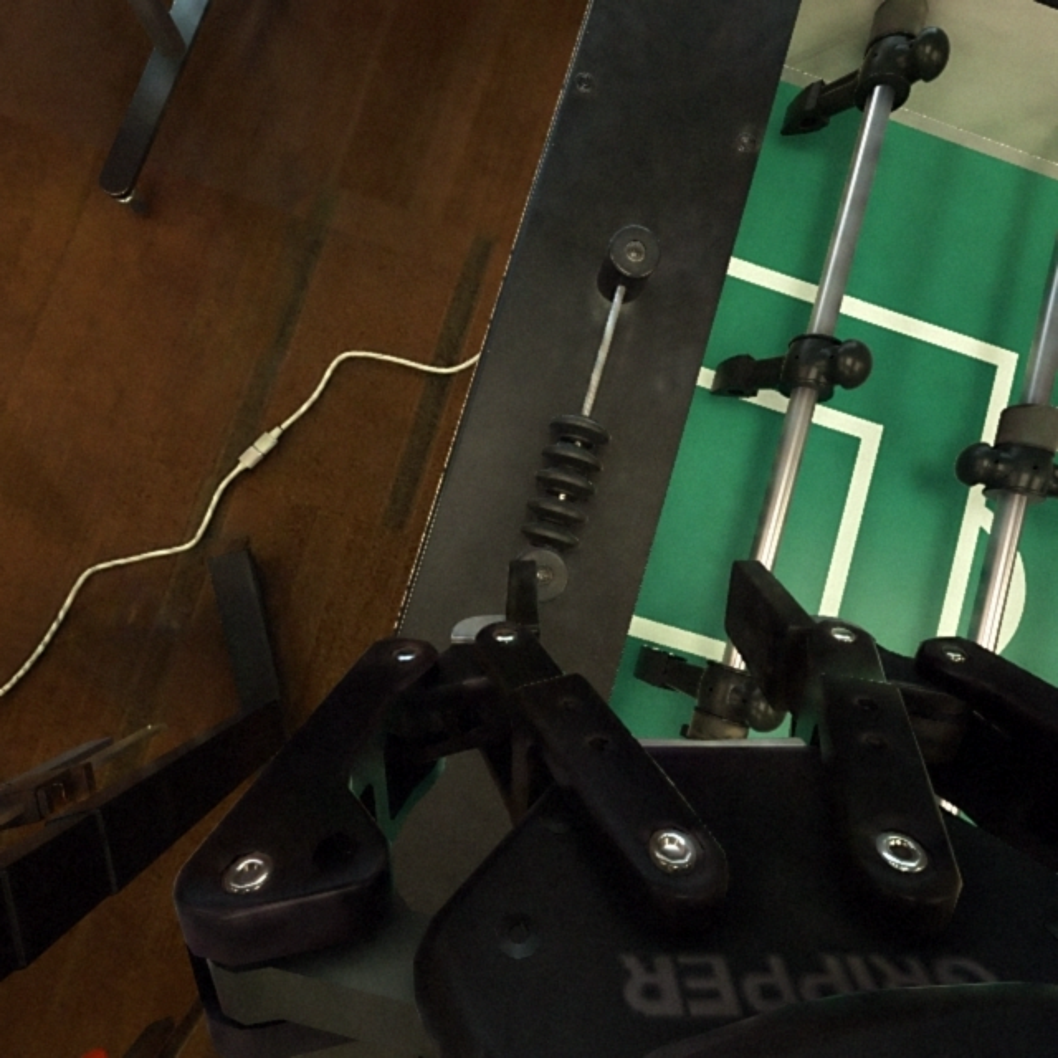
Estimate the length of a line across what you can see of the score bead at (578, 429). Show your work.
True span: about 3.1 cm
Opposite edges: (549, 421), (609, 438)
Span in pixels = sqrt((609 - 549)^2 + (438 - 421)^2) = 62 px
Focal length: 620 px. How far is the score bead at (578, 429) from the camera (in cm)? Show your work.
Depth = focal length * true span / span in pixels = 620 * 3.1 / 62 = 31.0 cm
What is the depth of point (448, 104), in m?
1.231
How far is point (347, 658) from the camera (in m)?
1.134
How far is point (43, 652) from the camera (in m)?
1.088
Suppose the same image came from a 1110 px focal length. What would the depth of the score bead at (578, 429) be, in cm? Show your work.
Depth = focal length * true span / span in pixels = 1110 * 3.1 / 62 = 55.5 cm
